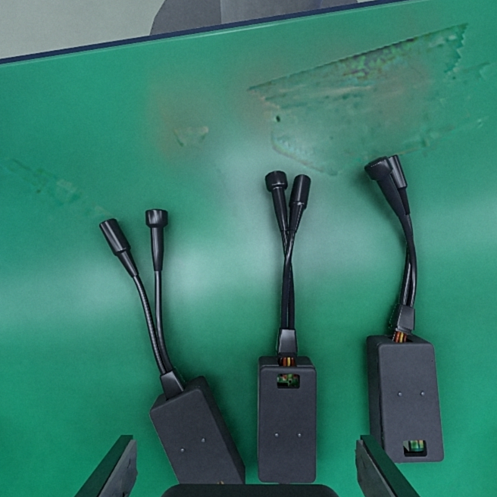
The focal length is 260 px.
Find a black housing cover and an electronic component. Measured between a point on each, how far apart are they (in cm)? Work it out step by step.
Black housing cover: pixel (298, 414), depth ≈ 15.8 cm
Electronic component: pixel (278, 189), depth ≈ 16.8 cm
Offset across the image ≈ 13.7 cm
Depth offset = 16.8 − 15.8 = 1.0 cm
Straight-line distance = √(offset across the image² + depth offset²) = √(13.7² + 1.0²) = 13.7 cm
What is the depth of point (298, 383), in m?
0.169
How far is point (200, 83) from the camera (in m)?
0.185
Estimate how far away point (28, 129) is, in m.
0.183
